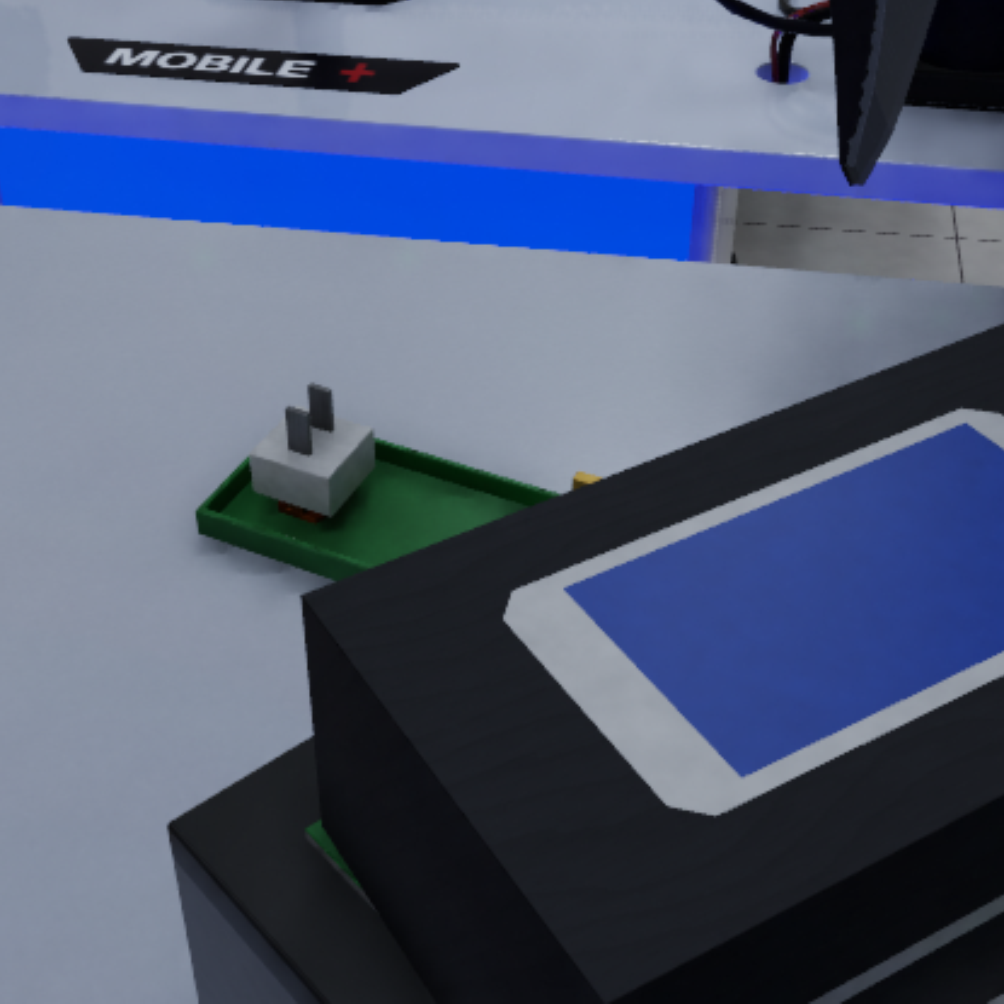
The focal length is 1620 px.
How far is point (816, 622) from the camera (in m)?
0.21
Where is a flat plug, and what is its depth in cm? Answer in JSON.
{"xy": [308, 451], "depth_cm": 44.1}
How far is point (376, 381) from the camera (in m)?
0.51
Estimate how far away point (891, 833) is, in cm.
18.2
